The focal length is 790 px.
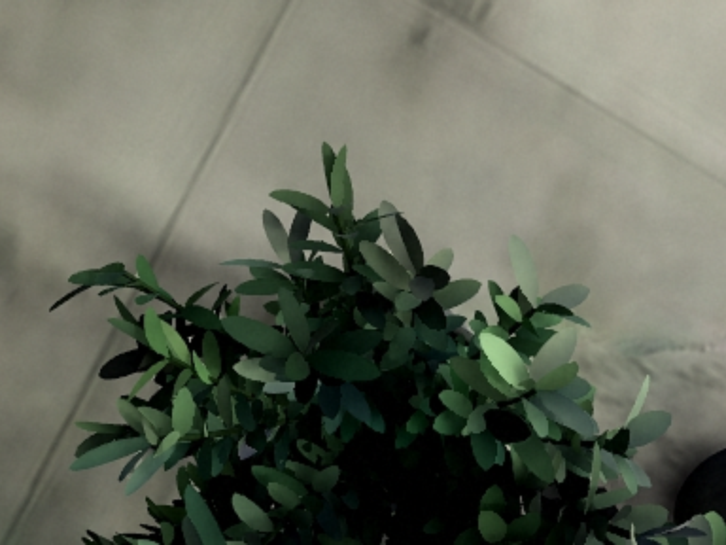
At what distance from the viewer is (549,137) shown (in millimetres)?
256

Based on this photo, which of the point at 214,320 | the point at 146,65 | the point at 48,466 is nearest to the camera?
the point at 214,320

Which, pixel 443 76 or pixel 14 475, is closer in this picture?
pixel 443 76

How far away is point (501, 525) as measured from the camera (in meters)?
0.133

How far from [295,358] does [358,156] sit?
14.0 cm

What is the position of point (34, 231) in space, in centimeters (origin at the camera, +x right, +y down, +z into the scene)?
(-11.0, -1.4, 26.5)

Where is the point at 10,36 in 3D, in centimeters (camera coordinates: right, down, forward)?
(-11.1, -7.4, 24.9)

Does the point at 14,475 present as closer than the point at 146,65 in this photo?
No

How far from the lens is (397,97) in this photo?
25.3 cm

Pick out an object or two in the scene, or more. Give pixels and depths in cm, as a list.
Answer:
- green bushy plant [365,457]: 19.4 cm

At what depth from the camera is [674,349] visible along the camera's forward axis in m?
0.275

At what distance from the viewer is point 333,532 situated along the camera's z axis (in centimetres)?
16.1

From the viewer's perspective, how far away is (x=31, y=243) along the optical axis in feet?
0.871

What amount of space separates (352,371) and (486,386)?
2.6 cm

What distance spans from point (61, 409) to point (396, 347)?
0.561ft

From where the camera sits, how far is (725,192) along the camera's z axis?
0.260m

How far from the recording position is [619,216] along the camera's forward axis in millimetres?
263

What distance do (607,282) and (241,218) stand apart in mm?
126
